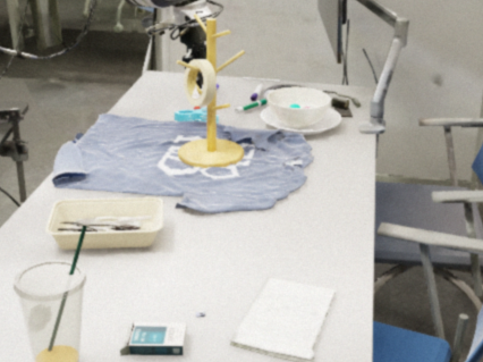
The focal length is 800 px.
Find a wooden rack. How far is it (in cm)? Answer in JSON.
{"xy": [194, 150], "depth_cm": 199.7}
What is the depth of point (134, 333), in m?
1.286
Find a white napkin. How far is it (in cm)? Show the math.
Location: (296, 325)
Opposite edges: (248, 307), (321, 328)
Size in the image = sqrt((321 - 248)^2 + (328 - 307)^2) = 76 px
True size ≈ 13.8 cm
Depth = focal length * true size / size in the image = 800 * 13.8 / 76 = 145.3 cm
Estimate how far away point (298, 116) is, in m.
2.152
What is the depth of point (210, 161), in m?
1.937
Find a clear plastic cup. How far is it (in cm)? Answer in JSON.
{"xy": [61, 347], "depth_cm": 118.2}
